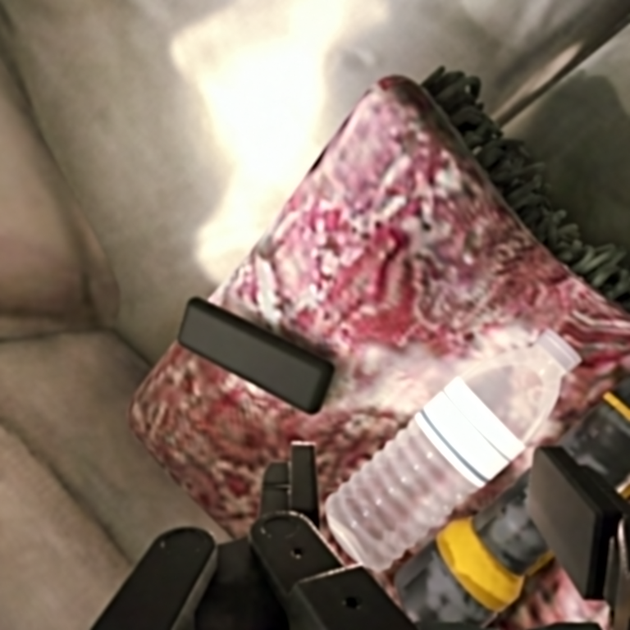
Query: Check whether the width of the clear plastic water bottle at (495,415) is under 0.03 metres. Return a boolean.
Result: false
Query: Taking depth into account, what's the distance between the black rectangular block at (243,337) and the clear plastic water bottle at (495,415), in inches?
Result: 6.7
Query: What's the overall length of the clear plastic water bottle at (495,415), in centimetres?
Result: 18.1
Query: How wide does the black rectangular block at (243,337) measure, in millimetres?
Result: 39
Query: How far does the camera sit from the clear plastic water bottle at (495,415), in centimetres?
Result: 36.6
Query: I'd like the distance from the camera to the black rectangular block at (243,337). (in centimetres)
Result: 40.6
